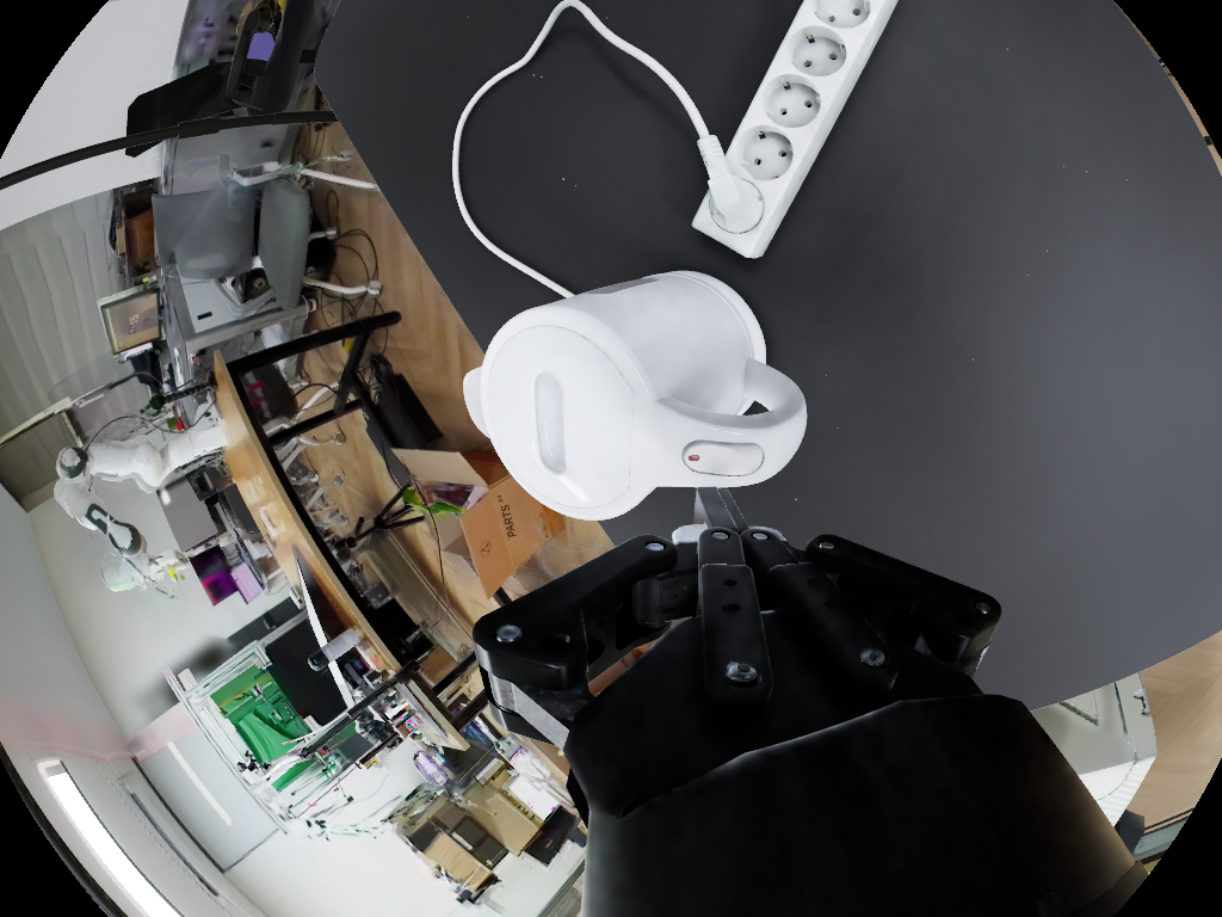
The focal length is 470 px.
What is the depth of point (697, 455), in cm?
21.2
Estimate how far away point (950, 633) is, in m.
0.079
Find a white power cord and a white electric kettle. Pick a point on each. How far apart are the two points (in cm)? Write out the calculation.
White power cord: at (485, 241), depth ~ 43.8 cm
White electric kettle: at (576, 434), depth ~ 23.6 cm
Offset across the image ~ 24.0 cm
Depth offset = 43.8 - 23.6 = 20.2 cm
Straight-line distance = sqrt(offset across the image**2 + depth offset**2) = sqrt(24.0**2 + 20.2**2) = 31.4 cm
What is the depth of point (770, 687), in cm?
6.6
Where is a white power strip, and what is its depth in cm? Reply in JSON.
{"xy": [814, 69], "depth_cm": 21.4}
